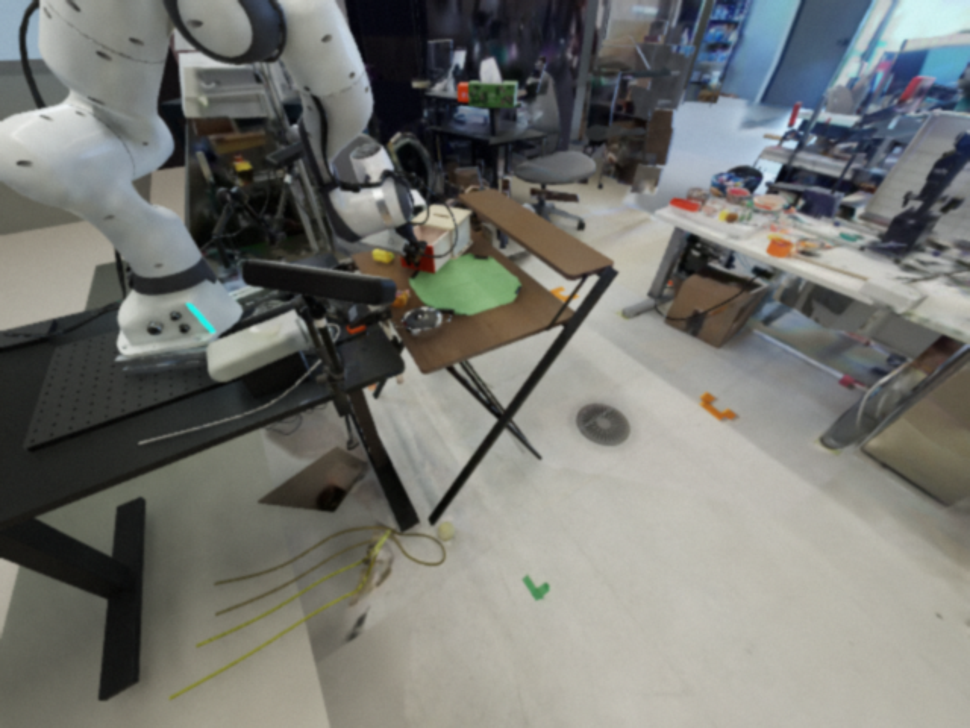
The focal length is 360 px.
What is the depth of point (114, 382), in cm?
72.0
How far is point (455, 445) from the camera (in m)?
1.516
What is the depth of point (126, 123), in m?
0.543
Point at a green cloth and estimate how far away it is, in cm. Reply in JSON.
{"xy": [464, 278], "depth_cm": 110.5}
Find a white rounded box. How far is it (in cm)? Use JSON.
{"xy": [253, 357], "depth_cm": 63.3}
